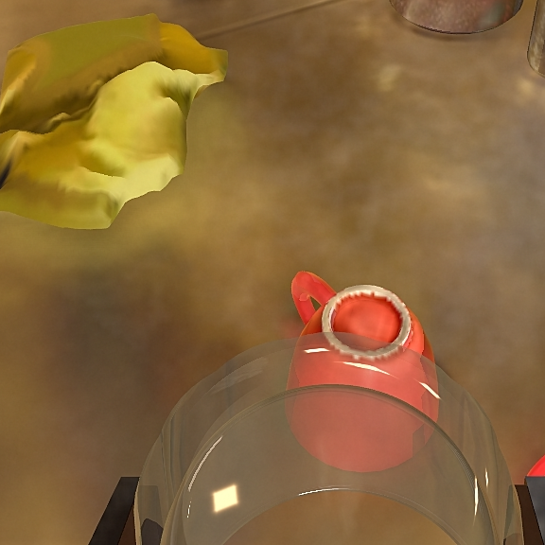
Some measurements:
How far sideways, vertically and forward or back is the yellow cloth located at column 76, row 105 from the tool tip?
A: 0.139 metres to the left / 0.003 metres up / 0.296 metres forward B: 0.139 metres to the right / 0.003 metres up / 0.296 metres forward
A
